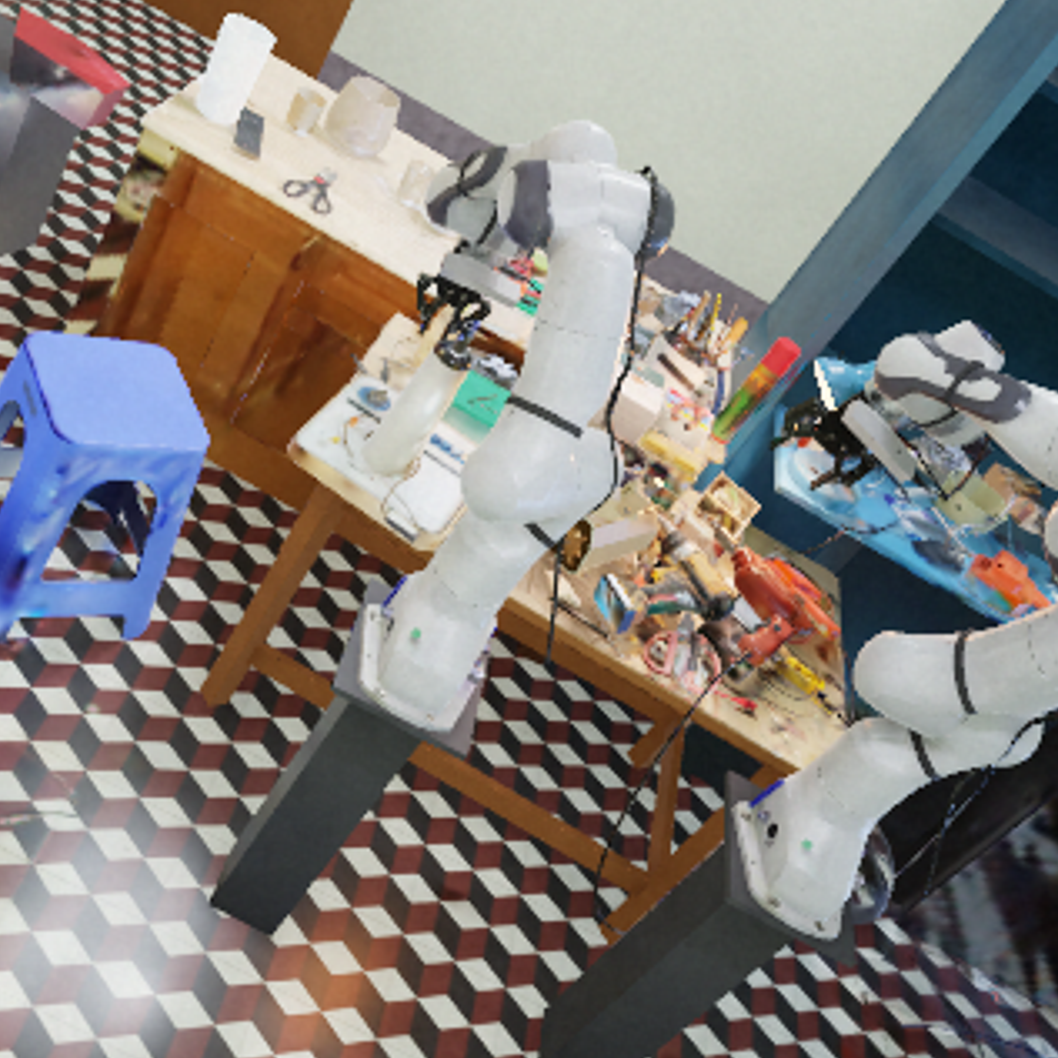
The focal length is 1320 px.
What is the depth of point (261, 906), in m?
2.051
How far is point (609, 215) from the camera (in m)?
1.562
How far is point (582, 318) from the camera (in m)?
1.521
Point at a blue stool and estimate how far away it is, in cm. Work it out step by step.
Position in the image: (128, 402)
Opposite edges: (23, 617), (115, 340)
Size in pixels = sqrt((115 - 23)^2 + (617 - 340)^2) = 292 px
Real size ≈ 49.9 cm
Depth = focal length * real size / size in pixels = 1320 * 49.9 / 292 = 225.6 cm
